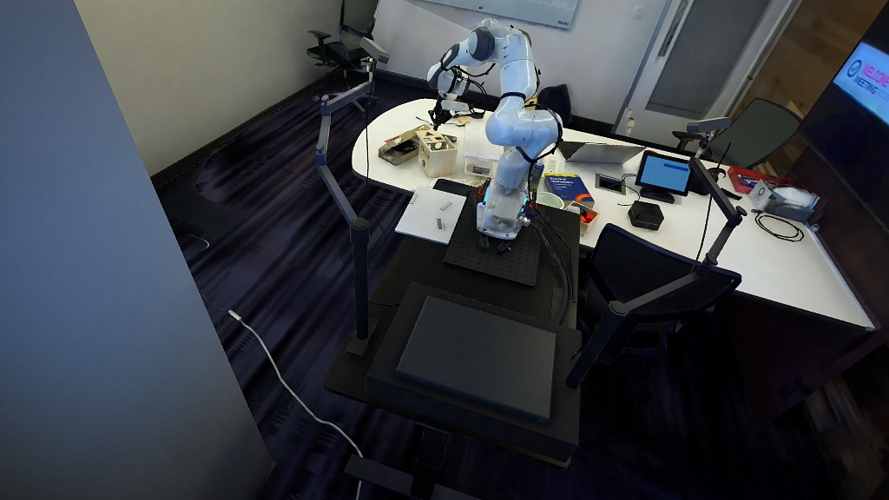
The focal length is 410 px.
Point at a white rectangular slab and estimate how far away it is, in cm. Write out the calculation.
Position in the image: (437, 217)
Endpoints: (406, 208), (457, 221)
Span in pixels = sqrt((457 - 406)**2 + (221 - 208)**2) = 53 px
Physical span ~ 19.8 cm
Depth = focal length * physical span / span in pixels = 410 * 19.8 / 53 = 153.2 cm
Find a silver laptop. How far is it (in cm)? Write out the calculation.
Position in the image: (604, 154)
Endpoints: (560, 151), (635, 155)
Span in pixels = sqrt((635 - 560)**2 + (155 - 151)**2) = 75 px
Physical span ~ 39.7 cm
Depth = focal length * physical span / span in pixels = 410 * 39.7 / 75 = 217.0 cm
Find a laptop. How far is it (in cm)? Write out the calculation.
Position in the image: (460, 358)
Endpoints: (411, 333), (553, 379)
Span in pixels = sqrt((553 - 411)**2 + (379 - 333)**2) = 149 px
Physical span ~ 34.7 cm
Depth = focal length * physical span / span in pixels = 410 * 34.7 / 149 = 95.5 cm
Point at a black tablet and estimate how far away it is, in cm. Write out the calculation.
Position in the image: (672, 173)
Endpoints: (638, 172), (690, 184)
Span in pixels = sqrt((690 - 638)**2 + (184 - 172)**2) = 53 px
Physical span ~ 26.1 cm
Depth = focal length * physical span / span in pixels = 410 * 26.1 / 53 = 201.9 cm
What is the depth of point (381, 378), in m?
0.908
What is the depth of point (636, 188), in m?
2.143
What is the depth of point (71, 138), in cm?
57.7
